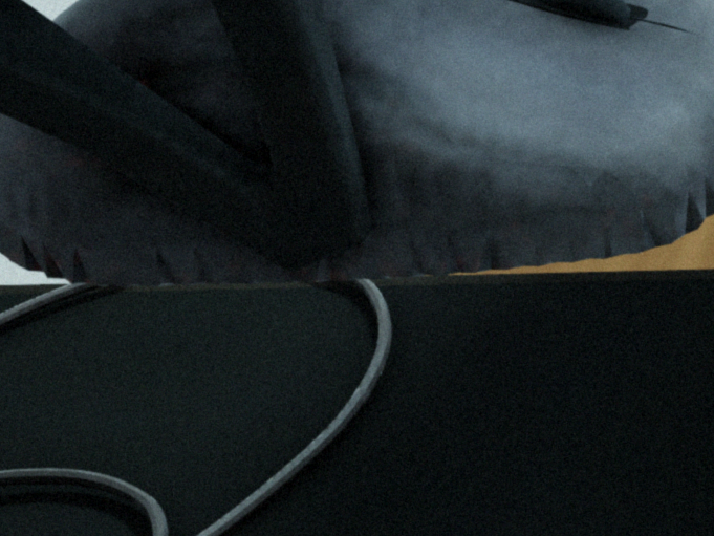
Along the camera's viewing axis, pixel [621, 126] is 0.432 m out.
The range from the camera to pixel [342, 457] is 0.581 m.
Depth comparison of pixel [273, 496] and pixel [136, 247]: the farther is pixel [273, 496].
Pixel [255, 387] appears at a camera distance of 0.607 m.
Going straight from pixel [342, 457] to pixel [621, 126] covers 0.162 m.
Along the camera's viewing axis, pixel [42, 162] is 0.451 m out.
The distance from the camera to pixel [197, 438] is 0.596 m.
